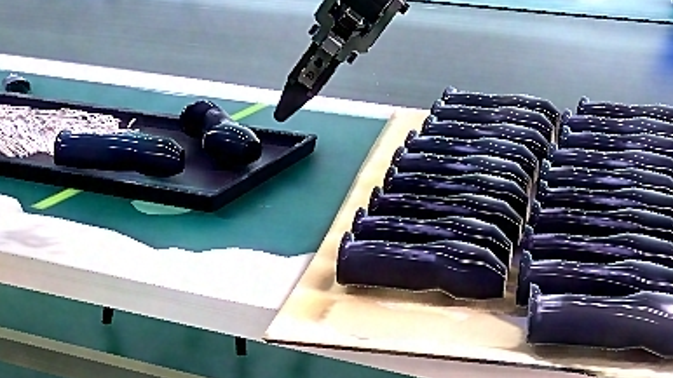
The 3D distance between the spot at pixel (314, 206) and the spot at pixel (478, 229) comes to sixteen centimetres.
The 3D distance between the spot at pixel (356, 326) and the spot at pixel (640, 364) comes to fourteen centimetres.
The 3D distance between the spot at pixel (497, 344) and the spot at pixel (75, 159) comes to thirty-six centimetres.
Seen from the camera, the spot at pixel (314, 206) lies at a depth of eighty-nine centimetres.
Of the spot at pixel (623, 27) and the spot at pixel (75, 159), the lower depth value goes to the spot at pixel (75, 159).
